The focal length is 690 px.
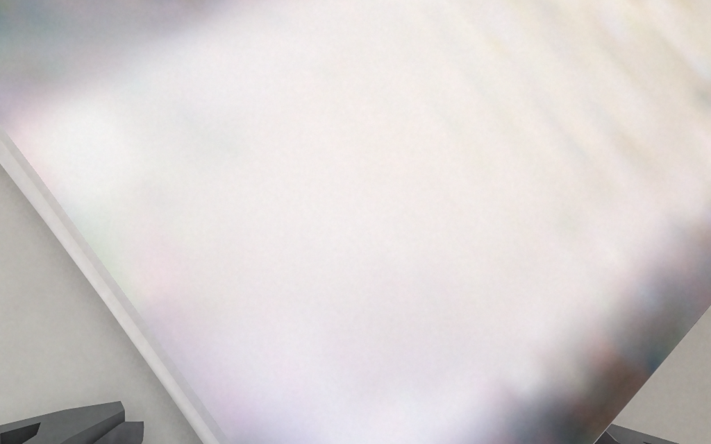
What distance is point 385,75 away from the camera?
0.125m

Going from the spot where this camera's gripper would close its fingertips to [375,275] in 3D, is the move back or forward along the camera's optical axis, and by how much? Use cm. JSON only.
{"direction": "back", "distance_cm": 2.0}

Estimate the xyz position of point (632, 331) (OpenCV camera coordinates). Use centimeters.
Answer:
(4.4, 1.7, 10.9)

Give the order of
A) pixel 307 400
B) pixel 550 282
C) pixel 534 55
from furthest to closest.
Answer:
pixel 534 55 > pixel 550 282 > pixel 307 400

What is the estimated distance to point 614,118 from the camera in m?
0.132

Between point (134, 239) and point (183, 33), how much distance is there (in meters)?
0.041

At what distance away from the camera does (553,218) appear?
11.7 cm

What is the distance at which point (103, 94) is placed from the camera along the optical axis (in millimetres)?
106

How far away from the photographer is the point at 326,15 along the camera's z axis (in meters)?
0.129

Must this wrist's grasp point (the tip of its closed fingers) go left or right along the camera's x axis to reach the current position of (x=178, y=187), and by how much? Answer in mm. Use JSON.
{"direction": "left", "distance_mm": 26}

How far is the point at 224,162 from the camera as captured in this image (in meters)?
0.105

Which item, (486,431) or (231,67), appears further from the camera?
(231,67)

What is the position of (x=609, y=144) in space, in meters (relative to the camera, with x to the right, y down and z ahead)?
(0.047, -0.014, 0.129)

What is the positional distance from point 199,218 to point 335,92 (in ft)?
0.115

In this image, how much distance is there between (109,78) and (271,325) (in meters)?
0.047

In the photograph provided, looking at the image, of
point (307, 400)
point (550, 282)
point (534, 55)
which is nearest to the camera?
point (307, 400)

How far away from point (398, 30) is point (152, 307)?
71 mm

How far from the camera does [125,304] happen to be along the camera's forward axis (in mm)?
93

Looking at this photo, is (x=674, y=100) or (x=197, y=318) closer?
(x=197, y=318)

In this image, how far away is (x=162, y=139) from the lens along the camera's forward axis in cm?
10.4

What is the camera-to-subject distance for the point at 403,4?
0.444 ft

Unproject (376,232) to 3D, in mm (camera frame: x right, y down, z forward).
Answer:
(3, 2, 106)

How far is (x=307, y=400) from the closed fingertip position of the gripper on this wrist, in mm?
36

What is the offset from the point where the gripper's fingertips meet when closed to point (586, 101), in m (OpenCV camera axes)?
(0.044, -0.061, 0.011)

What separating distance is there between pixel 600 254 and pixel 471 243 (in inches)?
0.91

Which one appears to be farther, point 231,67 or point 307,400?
point 231,67

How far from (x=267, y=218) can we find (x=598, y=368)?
54 millimetres
